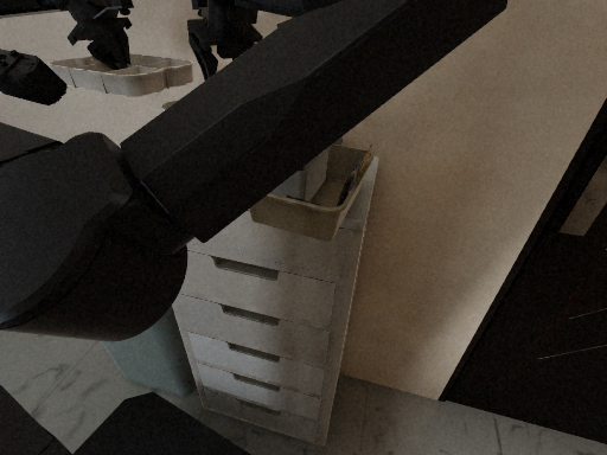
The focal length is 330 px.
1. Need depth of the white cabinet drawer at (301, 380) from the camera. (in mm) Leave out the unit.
968
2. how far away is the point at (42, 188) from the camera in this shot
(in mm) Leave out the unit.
211
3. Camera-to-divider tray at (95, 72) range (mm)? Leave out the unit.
564
